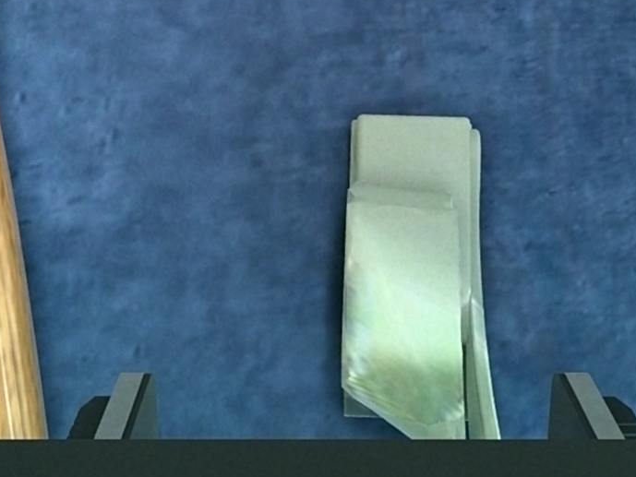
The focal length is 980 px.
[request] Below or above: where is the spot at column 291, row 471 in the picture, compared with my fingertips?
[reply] below
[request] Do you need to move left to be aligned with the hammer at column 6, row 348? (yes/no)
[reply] yes
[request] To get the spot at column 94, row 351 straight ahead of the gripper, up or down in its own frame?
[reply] down
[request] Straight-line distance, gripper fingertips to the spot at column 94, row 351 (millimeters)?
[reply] 167
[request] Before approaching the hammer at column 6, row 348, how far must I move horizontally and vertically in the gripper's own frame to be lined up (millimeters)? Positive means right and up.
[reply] (-110, -37)
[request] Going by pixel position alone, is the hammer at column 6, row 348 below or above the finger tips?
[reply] above
